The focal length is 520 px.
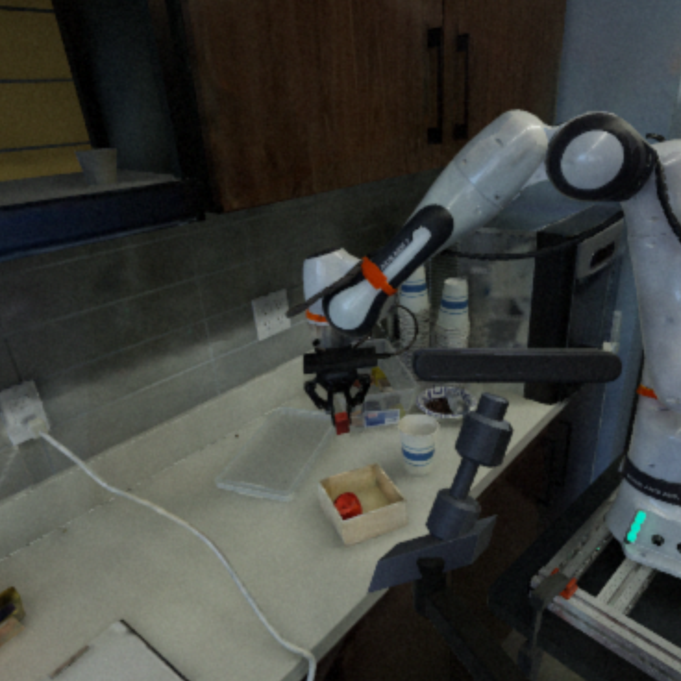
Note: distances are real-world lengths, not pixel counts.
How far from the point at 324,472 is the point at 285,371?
0.366 meters

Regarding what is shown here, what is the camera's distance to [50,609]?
0.858 m

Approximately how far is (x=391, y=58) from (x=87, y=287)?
73.2cm

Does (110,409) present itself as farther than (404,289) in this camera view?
No

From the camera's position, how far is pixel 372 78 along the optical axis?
965 mm

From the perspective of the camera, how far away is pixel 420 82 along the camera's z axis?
1.069 m

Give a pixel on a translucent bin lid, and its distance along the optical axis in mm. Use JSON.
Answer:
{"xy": [263, 476], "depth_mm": 1150}

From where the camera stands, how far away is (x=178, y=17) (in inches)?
27.80

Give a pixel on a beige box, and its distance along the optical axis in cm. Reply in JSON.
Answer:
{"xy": [374, 519], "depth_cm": 94.8}

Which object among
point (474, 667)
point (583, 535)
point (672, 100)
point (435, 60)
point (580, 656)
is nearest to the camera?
point (474, 667)

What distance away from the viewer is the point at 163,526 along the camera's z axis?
3.375 ft

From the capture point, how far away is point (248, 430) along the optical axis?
134.0 centimetres

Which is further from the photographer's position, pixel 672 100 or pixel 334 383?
pixel 672 100

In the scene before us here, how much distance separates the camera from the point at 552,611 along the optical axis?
805 millimetres

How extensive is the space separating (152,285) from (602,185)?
2.817 ft

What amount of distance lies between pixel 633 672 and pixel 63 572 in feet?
3.092

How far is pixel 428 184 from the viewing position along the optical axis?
1758 mm

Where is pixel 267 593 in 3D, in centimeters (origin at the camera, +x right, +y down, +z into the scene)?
(-12.6, 43.0, 86.5)

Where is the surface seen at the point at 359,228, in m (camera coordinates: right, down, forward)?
(0.055, -0.334, 1.553)
